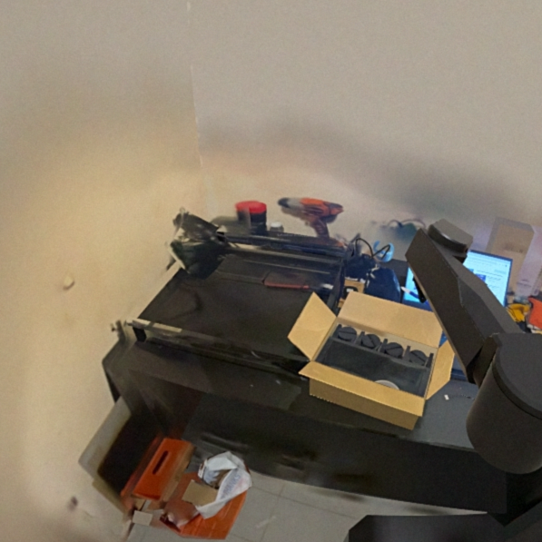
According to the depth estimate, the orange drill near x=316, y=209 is 54.4 in from the camera.
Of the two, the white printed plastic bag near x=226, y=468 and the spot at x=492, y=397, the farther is the white printed plastic bag near x=226, y=468.
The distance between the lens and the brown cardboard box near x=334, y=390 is 32.9 in.
